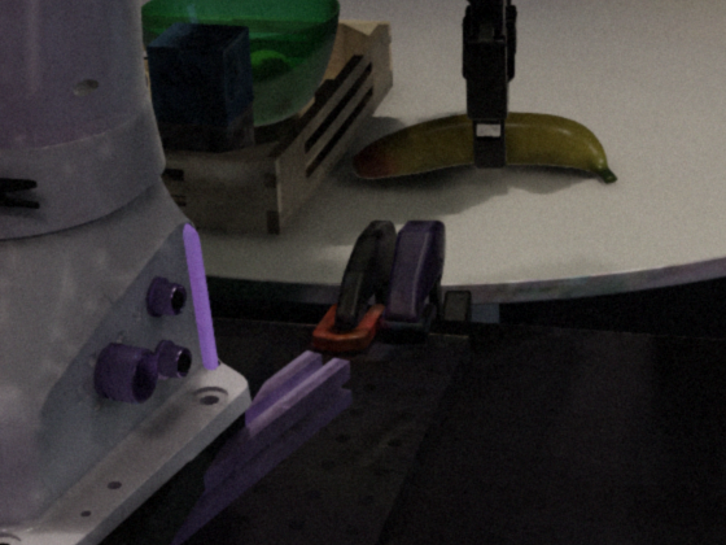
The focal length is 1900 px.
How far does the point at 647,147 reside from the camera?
1.359 meters

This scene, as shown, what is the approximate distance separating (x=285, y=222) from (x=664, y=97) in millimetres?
362

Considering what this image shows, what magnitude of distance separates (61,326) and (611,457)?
282 mm

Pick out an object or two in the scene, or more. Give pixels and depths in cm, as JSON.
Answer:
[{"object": "blue block", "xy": [199, 94], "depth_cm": 126.5}, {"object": "yellow banana", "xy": [442, 145], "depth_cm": 131.5}]

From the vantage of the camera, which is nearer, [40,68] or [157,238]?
[40,68]

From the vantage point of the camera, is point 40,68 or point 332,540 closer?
point 40,68

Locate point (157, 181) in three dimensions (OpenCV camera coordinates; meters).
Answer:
(-0.090, -0.040, 0.831)

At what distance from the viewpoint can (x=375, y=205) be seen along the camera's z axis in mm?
1282

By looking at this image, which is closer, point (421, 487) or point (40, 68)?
point (40, 68)

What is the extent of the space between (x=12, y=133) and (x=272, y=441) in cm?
20.6

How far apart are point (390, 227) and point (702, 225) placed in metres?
0.276

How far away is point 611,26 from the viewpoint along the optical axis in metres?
1.619

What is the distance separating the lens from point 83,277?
77.8 centimetres

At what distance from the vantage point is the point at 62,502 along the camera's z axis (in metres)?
0.769

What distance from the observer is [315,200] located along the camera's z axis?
1.294 metres

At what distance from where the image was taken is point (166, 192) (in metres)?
0.836

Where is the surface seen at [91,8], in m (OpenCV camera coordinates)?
(-0.110, -0.107, 0.764)

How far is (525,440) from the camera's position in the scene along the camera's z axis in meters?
0.918
